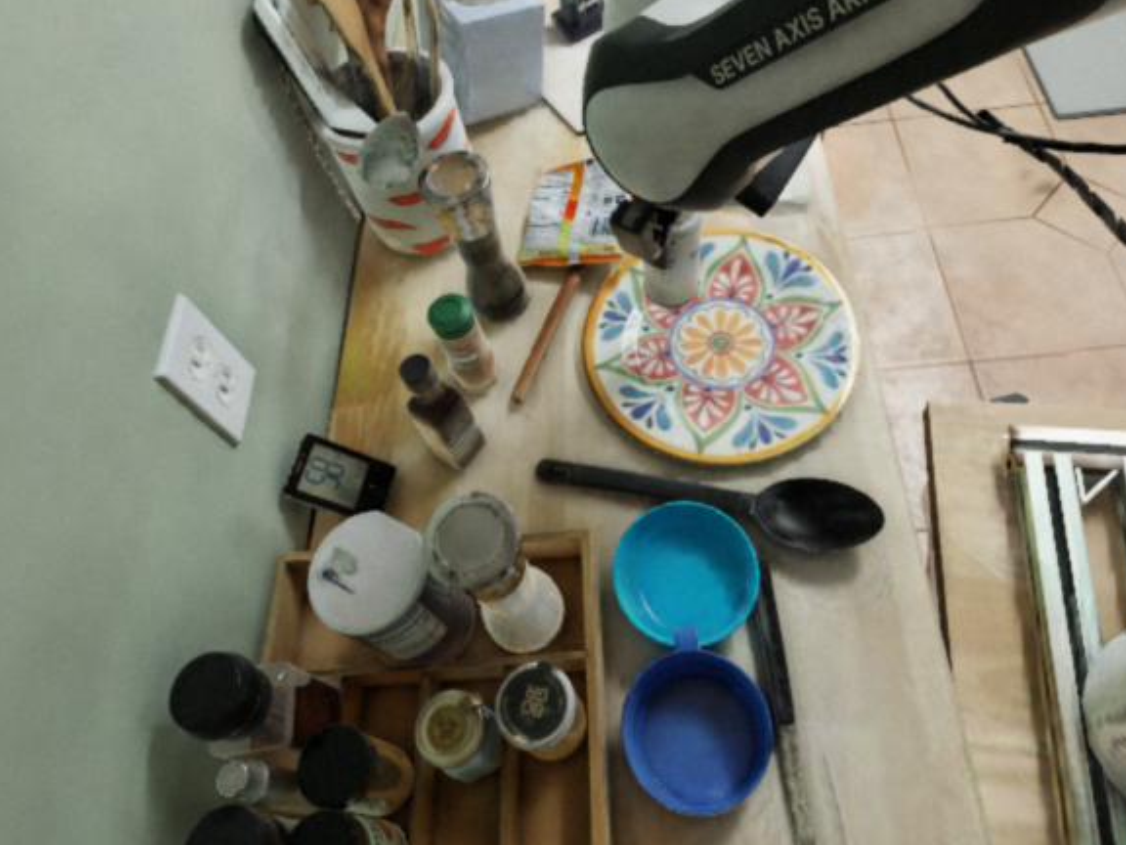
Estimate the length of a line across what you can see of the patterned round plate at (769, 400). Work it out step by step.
Actual size ≈ 26.4 cm
Edges: (594, 397), (850, 300)
Size in pixels = √((850 - 594)² + (397 - 300)²) = 274 px
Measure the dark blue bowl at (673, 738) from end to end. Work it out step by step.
Actual size ≈ 10.7 cm
Edges: (641, 785), (746, 674)
Size in pixels = √((746 - 641)² + (785 - 674)²) = 153 px
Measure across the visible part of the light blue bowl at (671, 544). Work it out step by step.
Actual size ≈ 11.6 cm
Edges: (611, 574), (758, 574)
Size in pixels = 758 - 611 = 147 px
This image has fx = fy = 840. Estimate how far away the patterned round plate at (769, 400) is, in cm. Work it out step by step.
Distance = focal length · actual size / size in pixels = 840 · 26.4 / 274 = 80.9 cm
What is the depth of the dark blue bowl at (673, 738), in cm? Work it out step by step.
Distance = focal length · actual size / size in pixels = 840 · 10.7 / 153 = 58.7 cm
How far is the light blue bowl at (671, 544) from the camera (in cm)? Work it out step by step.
Distance = focal length · actual size / size in pixels = 840 · 11.6 / 147 = 66.3 cm
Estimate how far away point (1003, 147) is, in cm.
209.7
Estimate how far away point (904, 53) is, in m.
0.277
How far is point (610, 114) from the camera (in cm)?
38.4
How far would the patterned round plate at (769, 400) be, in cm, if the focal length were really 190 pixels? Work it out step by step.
Distance = focal length · actual size / size in pixels = 190 · 26.4 / 274 = 18.3 cm
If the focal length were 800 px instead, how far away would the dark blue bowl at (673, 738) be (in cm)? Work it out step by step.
Distance = focal length · actual size / size in pixels = 800 · 10.7 / 153 = 55.9 cm
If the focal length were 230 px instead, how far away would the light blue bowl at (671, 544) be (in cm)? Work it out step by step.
Distance = focal length · actual size / size in pixels = 230 · 11.6 / 147 = 18.1 cm
